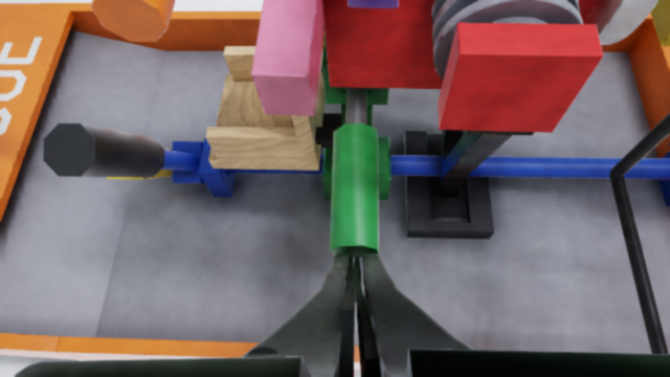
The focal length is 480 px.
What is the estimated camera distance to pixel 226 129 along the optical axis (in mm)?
182

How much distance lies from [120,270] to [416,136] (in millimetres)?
161

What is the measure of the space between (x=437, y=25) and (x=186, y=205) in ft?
0.582

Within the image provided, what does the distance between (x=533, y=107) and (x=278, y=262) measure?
0.156m

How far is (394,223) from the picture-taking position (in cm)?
23.8

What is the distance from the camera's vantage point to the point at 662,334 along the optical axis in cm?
12.0

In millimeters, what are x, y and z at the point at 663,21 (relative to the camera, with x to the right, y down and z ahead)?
(79, -40, 116)

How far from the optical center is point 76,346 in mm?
193

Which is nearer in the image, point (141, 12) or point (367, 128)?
point (141, 12)

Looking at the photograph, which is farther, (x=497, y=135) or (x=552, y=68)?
(x=497, y=135)

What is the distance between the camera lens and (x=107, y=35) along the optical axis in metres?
0.282

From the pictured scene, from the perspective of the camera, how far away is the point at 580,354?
3.3 centimetres

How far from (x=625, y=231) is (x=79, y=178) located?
0.241 meters

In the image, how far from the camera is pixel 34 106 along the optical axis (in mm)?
238

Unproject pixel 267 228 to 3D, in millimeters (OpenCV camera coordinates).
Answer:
(-34, 20, 240)

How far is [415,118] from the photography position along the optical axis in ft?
0.868

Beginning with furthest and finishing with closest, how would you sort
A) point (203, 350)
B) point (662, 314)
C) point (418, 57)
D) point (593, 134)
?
point (593, 134) → point (662, 314) → point (203, 350) → point (418, 57)
